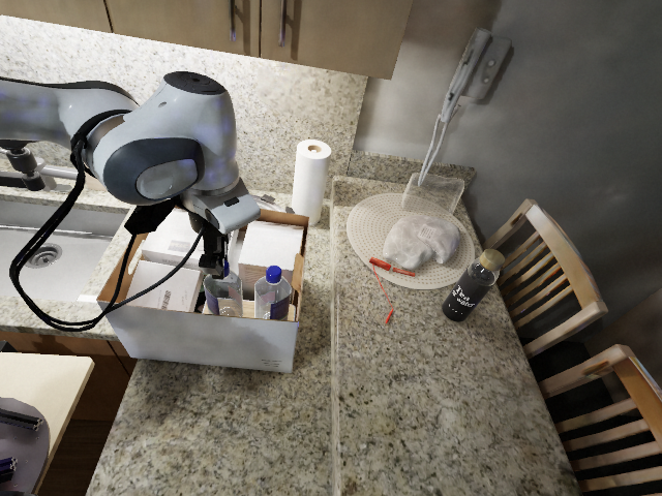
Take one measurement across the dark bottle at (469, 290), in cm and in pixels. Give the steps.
True span ≈ 7.1 cm
Edge pixels: (456, 282), (481, 299)
Span in pixels = √((481 − 456)² + (299 − 282)²) = 30 px
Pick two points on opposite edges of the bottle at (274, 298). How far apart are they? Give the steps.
True span ≈ 7.3 cm
Edge pixels: (254, 298), (290, 298)
Span in pixels = 290 − 254 = 36 px
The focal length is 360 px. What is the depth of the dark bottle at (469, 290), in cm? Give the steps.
Depth = focal length × true span / span in pixels = 360 × 7.1 / 30 = 85.2 cm
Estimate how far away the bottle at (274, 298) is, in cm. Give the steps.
Depth = focal length × true span / span in pixels = 360 × 7.3 / 36 = 73.0 cm
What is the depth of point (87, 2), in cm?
66.0
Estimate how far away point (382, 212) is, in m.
1.20
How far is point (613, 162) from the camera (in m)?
1.29
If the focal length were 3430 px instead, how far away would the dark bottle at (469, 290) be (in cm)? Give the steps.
Depth = focal length × true span / span in pixels = 3430 × 7.1 / 30 = 811.8 cm
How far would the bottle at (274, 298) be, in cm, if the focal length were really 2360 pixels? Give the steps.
Depth = focal length × true span / span in pixels = 2360 × 7.3 / 36 = 478.6 cm
